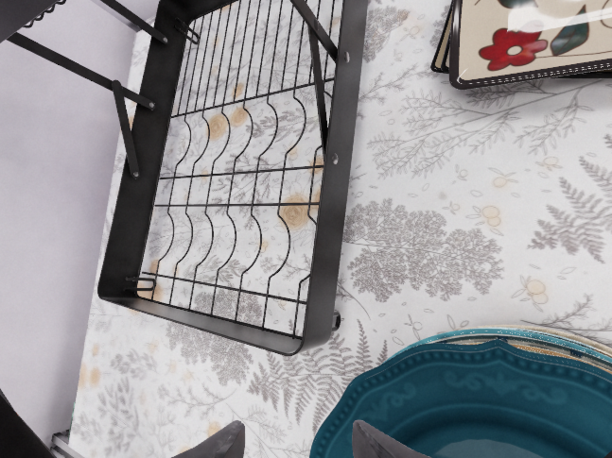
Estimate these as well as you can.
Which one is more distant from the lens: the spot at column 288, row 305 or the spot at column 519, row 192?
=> the spot at column 288, row 305
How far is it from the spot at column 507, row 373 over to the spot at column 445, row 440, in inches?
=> 2.0 inches
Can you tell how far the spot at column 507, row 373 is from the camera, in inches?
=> 6.8 inches
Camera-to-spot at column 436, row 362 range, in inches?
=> 7.3 inches
